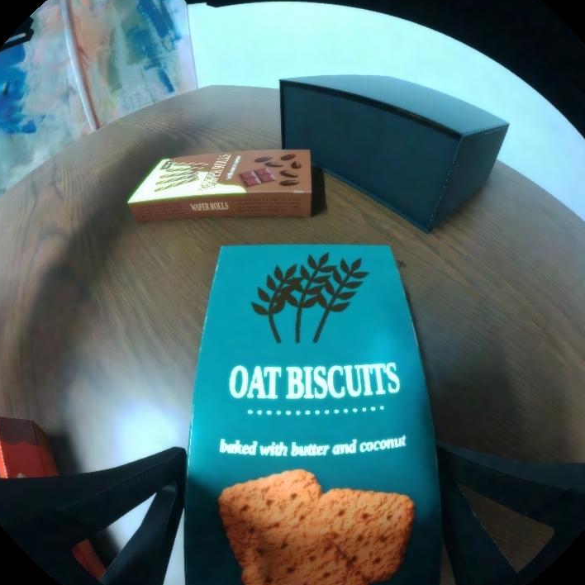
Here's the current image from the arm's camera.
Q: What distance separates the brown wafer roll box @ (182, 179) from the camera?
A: About 7.3 inches from the camera.
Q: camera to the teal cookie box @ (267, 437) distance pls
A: It's roughly 2.7 inches from the lens.
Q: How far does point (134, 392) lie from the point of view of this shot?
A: Close to 4.4 inches.
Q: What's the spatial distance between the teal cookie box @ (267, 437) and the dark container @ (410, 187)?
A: Roughly 7.3 inches.
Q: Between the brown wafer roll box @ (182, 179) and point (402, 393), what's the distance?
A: About 8.2 inches.
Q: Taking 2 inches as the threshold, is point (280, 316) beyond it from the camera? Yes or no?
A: Yes
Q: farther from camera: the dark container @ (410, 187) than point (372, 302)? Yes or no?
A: Yes
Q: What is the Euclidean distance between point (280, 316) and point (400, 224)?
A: I'd say 5.5 inches.
